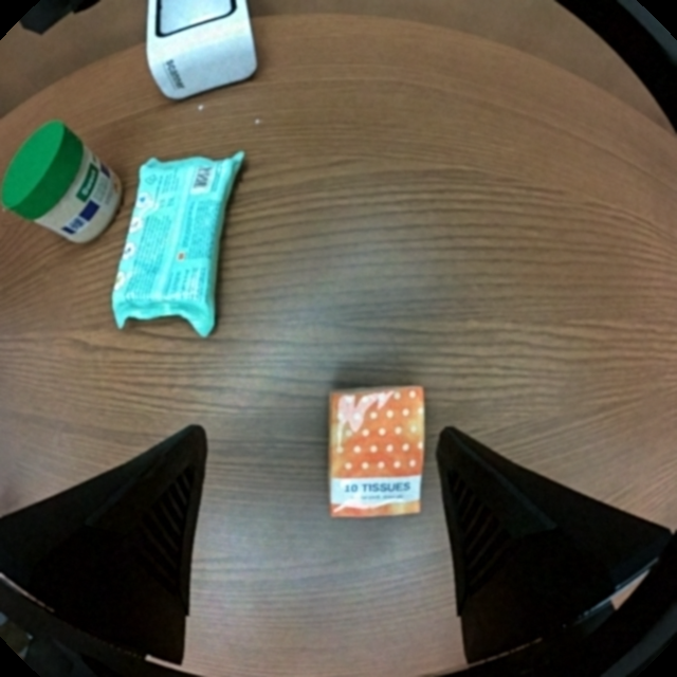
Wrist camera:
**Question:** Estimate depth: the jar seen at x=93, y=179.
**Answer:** 5.8 inches

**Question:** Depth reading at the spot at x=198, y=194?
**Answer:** 6.7 inches

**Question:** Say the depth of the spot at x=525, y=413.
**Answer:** 7.5 inches

